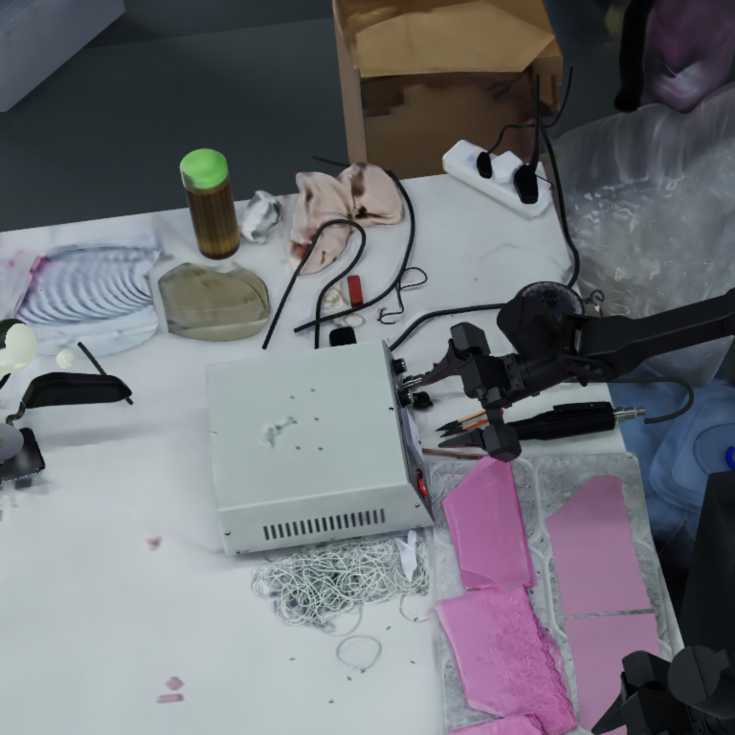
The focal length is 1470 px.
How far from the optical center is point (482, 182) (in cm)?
246.8

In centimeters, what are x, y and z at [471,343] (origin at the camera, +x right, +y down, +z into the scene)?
(13.6, -3.2, 192.6)

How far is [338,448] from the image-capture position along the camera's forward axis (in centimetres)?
201.0

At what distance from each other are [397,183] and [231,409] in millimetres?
617

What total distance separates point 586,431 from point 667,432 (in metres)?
0.648

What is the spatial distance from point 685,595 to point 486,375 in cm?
70.3

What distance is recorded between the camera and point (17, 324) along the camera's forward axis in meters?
1.995

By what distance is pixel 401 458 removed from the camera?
1.992 meters

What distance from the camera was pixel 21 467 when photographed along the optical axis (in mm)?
2175

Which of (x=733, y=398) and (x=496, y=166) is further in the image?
(x=733, y=398)

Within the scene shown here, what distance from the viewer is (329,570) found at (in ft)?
6.588

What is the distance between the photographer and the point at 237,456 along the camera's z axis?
201.3 centimetres

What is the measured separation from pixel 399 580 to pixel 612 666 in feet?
1.014

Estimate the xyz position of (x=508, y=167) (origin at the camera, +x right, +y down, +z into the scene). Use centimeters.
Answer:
(23.6, -33.5, 245.4)

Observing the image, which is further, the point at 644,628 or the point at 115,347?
the point at 115,347

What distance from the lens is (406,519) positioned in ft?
6.660

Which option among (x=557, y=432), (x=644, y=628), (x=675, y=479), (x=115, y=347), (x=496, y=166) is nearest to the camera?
(x=644, y=628)
